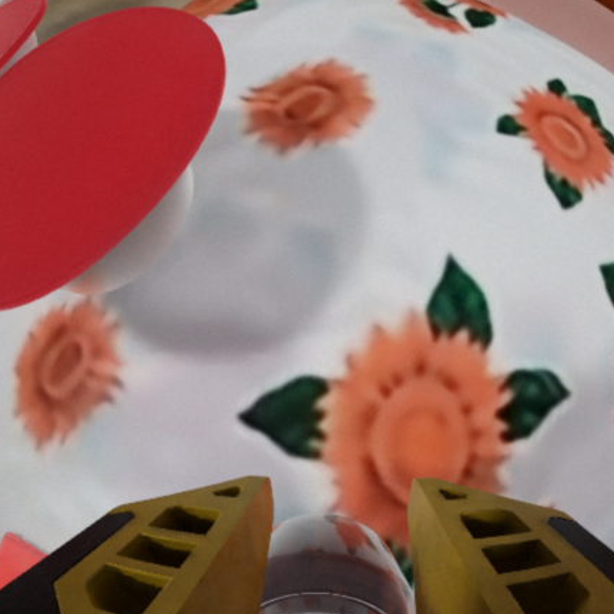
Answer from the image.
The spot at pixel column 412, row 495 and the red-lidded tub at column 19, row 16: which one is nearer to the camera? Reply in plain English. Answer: From the camera's viewpoint, the closer of the spot at pixel column 412, row 495 and the red-lidded tub at column 19, row 16 is the spot at pixel column 412, row 495.
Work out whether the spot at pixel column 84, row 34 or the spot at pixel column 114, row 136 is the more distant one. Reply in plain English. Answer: Between the spot at pixel column 84, row 34 and the spot at pixel column 114, row 136, the one lying at greater depth is the spot at pixel column 84, row 34.
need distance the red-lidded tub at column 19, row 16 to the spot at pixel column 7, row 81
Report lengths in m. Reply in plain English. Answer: The estimated distance from the spot at pixel column 7, row 81 to the red-lidded tub at column 19, row 16 is 0.084 metres.
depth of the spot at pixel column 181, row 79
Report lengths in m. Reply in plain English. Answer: From the lens, the spot at pixel column 181, row 79 is about 0.104 metres away.
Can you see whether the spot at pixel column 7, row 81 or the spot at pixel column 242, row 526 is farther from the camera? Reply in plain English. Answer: When the spot at pixel column 7, row 81 and the spot at pixel column 242, row 526 are compared by camera distance, the farther is the spot at pixel column 7, row 81.
